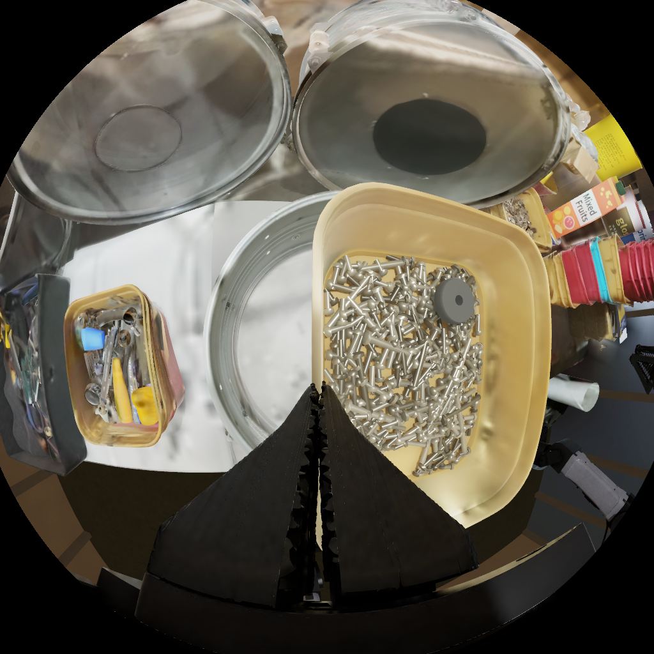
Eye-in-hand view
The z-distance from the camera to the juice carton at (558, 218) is 13 inches.
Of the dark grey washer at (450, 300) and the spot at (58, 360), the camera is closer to the dark grey washer at (450, 300).
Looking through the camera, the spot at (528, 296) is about 5 inches away.
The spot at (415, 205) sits 4 inches from the camera.
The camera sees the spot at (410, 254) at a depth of 6 inches.
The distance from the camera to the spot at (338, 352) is 5 inches.
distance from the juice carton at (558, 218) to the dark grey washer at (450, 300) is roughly 21 inches
